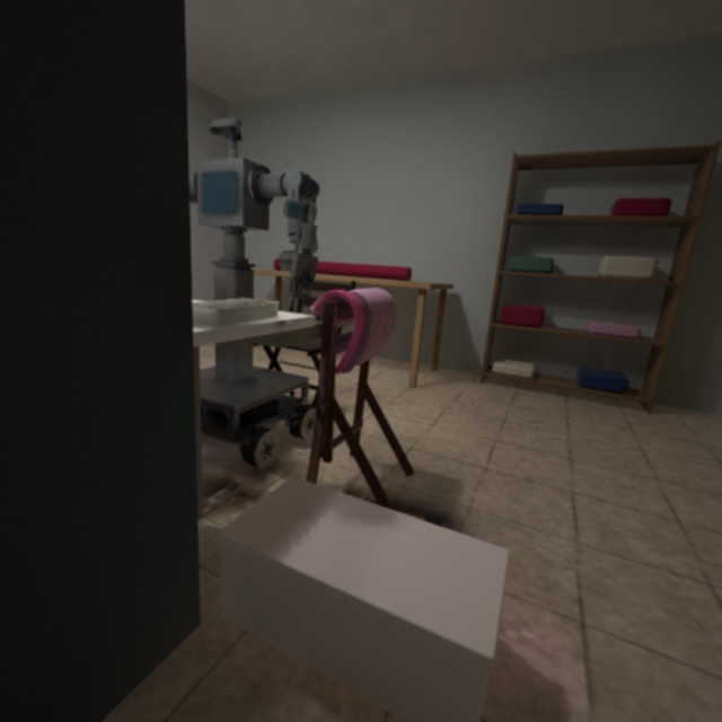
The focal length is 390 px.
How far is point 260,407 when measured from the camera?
1.93 metres

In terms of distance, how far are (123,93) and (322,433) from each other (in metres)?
1.17

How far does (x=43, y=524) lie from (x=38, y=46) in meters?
0.69

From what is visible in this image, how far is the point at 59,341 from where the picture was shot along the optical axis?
59.7cm

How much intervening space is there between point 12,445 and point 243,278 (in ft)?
4.54

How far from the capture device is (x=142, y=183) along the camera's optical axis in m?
0.68

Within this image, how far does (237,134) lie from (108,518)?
5.318 ft

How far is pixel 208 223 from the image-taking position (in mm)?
1787

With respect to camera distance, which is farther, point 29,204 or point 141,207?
point 141,207

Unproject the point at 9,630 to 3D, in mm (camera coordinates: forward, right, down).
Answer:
(599, -544, 417)

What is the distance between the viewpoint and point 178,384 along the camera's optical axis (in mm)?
813

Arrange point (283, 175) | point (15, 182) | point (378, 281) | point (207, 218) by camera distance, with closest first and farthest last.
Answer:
point (15, 182)
point (283, 175)
point (207, 218)
point (378, 281)

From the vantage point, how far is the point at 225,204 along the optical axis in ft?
5.65

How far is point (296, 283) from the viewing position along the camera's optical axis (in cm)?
137.0

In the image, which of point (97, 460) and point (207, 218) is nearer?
point (97, 460)

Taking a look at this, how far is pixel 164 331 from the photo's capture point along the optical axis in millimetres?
761

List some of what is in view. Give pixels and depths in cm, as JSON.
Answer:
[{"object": "dark brown chair", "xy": [322, 434], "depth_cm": 151.5}, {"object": "long grey-green tray", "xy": [261, 309], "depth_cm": 113.3}, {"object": "pink clothes", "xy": [369, 305], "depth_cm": 153.1}]

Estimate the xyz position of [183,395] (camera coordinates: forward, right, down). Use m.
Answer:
(0.828, -0.381, 0.074)
